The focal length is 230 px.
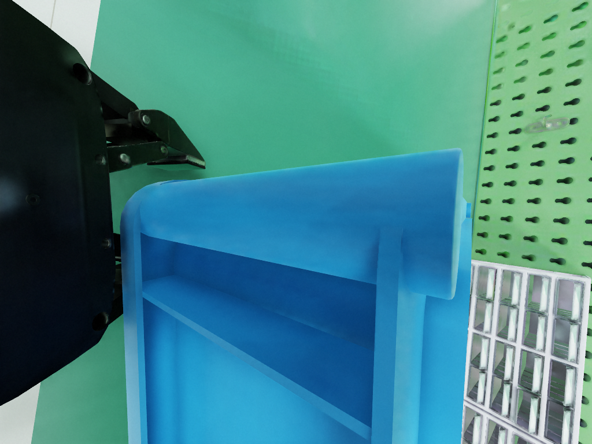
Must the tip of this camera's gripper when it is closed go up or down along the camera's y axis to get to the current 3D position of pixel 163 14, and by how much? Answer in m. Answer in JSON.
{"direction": "up", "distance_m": 0.133}

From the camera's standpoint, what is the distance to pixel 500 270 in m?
0.527

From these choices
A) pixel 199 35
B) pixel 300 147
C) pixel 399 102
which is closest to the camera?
pixel 199 35

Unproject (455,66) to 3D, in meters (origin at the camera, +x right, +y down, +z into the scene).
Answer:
(0.376, -0.365, 0.539)

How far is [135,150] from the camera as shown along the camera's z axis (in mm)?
94

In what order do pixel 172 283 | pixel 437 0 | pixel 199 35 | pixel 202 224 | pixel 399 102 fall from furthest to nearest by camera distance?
pixel 437 0 > pixel 399 102 > pixel 199 35 > pixel 172 283 > pixel 202 224

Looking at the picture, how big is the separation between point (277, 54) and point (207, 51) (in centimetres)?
7.2

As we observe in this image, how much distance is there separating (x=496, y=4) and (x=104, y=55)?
111.4cm

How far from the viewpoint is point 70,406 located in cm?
14.1

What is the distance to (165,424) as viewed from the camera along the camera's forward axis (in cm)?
9.7

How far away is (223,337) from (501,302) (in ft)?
2.261

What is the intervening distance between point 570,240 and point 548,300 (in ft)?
0.673

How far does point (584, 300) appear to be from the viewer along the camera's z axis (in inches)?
16.98

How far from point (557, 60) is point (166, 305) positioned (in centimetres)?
101.0

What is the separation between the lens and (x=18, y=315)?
0.162 feet

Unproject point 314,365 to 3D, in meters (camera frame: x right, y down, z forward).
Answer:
(0.003, 0.027, 0.043)

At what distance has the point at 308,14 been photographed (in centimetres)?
24.4

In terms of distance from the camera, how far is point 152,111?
104 mm

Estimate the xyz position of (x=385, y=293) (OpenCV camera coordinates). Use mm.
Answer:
(11, 9, 28)

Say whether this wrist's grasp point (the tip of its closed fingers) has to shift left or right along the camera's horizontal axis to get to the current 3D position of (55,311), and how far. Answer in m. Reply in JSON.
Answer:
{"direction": "right", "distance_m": 0.016}

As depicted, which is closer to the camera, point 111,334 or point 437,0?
point 111,334

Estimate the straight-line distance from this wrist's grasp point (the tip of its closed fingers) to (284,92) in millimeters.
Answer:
150

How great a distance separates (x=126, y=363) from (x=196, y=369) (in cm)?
2.5

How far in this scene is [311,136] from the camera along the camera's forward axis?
257mm

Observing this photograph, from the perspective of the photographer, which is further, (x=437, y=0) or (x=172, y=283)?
(x=437, y=0)

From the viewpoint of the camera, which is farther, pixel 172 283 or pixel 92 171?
pixel 172 283

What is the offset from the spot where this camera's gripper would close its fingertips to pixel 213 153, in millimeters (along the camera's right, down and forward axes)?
(8, -44, 28)
